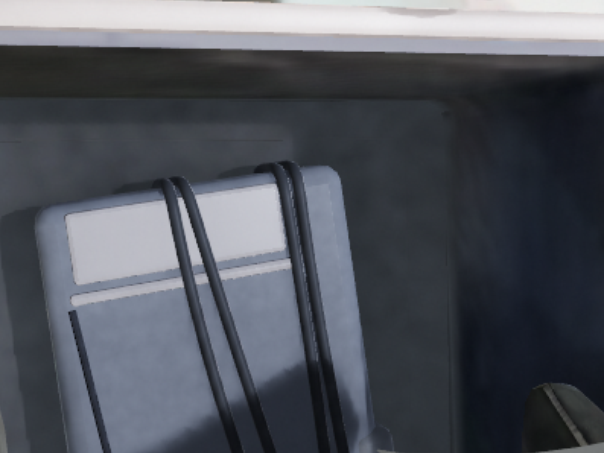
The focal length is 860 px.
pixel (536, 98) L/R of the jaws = right
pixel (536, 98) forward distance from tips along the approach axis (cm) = 4
